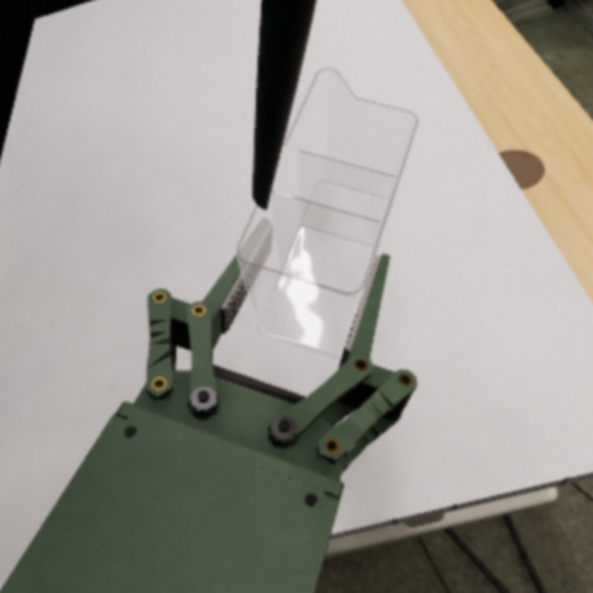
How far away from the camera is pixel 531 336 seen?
34.2 cm

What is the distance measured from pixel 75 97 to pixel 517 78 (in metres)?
0.511

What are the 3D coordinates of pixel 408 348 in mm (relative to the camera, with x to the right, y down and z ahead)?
(78, 36, 356)

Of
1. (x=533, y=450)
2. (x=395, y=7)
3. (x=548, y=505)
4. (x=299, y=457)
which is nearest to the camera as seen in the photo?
(x=299, y=457)

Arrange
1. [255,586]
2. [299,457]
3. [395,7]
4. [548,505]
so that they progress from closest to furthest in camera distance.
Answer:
[255,586] → [299,457] → [395,7] → [548,505]

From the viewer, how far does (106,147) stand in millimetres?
562

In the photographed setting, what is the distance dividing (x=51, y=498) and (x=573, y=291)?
15.17 inches

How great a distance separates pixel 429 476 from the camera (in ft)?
1.014

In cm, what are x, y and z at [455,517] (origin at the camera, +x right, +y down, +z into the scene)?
(25.5, 35.4, 82.7)

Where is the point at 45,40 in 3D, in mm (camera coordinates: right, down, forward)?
(-361, -369, 736)

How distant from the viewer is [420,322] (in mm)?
365

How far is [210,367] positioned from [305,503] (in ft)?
0.227

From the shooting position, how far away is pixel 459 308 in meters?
0.364

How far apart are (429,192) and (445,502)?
244 mm

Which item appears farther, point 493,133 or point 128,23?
point 128,23

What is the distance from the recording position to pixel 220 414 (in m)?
0.212

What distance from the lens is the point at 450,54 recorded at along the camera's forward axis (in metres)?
0.547

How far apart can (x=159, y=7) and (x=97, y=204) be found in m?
0.374

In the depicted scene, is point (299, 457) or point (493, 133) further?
point (493, 133)

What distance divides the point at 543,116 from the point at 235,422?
42.3 centimetres

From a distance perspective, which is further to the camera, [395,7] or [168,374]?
[395,7]

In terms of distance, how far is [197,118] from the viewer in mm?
554

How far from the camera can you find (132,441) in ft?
0.632
